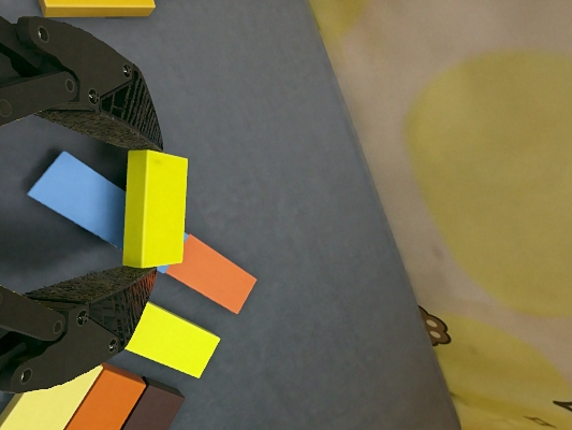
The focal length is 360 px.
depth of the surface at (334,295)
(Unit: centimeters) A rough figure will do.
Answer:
33
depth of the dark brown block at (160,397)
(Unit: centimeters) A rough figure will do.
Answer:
22
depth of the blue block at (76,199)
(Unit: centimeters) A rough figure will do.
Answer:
19
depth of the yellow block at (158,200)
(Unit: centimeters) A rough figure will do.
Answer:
18
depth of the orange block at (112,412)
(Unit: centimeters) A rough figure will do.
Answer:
21
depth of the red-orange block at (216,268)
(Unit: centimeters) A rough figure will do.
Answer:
24
